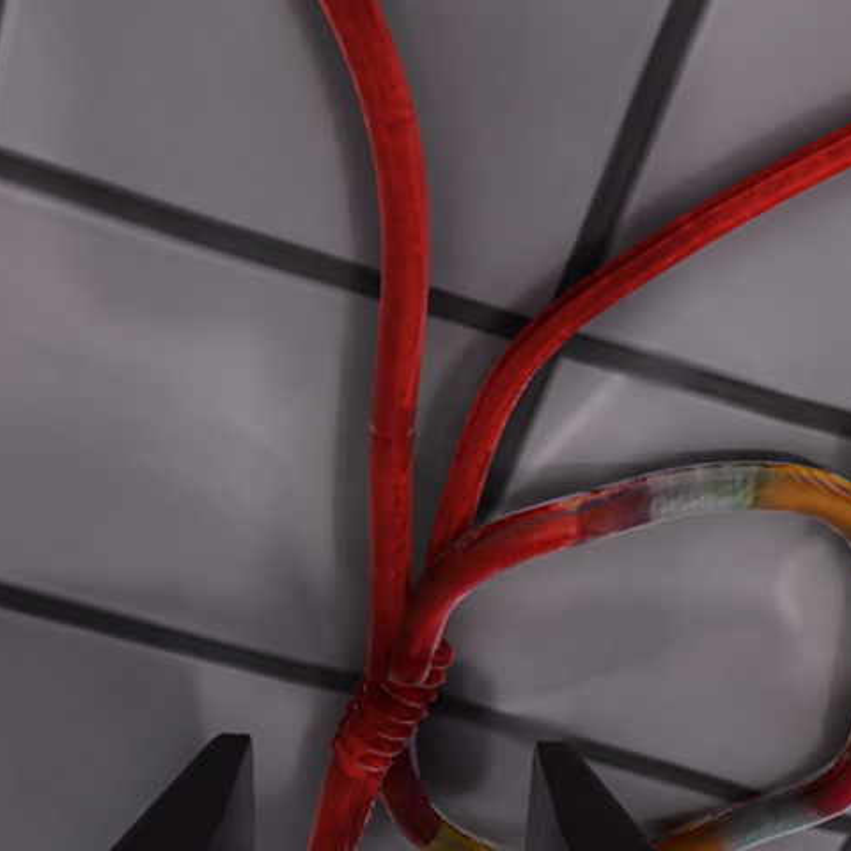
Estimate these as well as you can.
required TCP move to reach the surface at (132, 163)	Left: 1.9 cm, up: 5.4 cm, forward: 0.7 cm
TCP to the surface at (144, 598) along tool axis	0.8 cm
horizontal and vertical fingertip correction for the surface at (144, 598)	Left: 2.2 cm, up: 1.5 cm
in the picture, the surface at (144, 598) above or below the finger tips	Above
